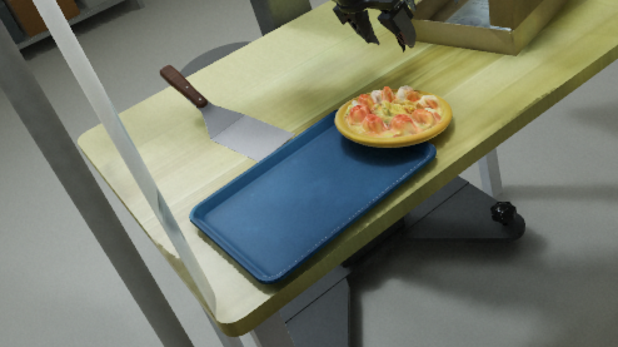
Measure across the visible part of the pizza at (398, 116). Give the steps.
True size ≈ 16.9 cm
Edges: (335, 120), (452, 113)
Apparent size = √((452 - 335)² + (120 - 113)²) = 117 px
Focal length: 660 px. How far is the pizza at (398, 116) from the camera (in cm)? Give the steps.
Depth = focal length × true size / apparent size = 660 × 16.9 / 117 = 95.3 cm
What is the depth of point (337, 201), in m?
0.880
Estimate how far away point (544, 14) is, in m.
1.112
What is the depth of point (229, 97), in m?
1.197
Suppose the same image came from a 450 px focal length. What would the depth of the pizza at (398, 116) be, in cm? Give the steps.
Depth = focal length × true size / apparent size = 450 × 16.9 / 117 = 65.0 cm
